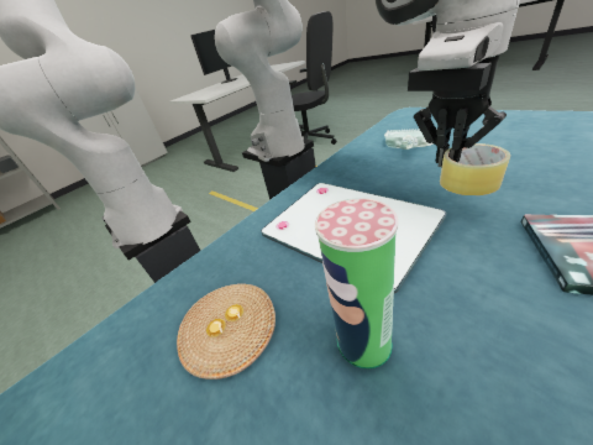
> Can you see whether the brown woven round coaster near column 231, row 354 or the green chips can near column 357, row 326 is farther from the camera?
Of the brown woven round coaster near column 231, row 354 and the green chips can near column 357, row 326, the more remote from the camera is the brown woven round coaster.
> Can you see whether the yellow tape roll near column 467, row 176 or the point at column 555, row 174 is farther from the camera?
Of the yellow tape roll near column 467, row 176 and the point at column 555, row 174, the more remote from the camera is the point at column 555, row 174.
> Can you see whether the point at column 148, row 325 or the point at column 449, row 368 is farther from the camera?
Of the point at column 148, row 325 and the point at column 449, row 368, the more remote from the camera is the point at column 148, row 325.
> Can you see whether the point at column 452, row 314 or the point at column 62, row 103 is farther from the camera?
Of the point at column 452, row 314 and the point at column 62, row 103, the more remote from the camera is the point at column 62, row 103.
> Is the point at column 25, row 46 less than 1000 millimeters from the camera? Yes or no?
Yes
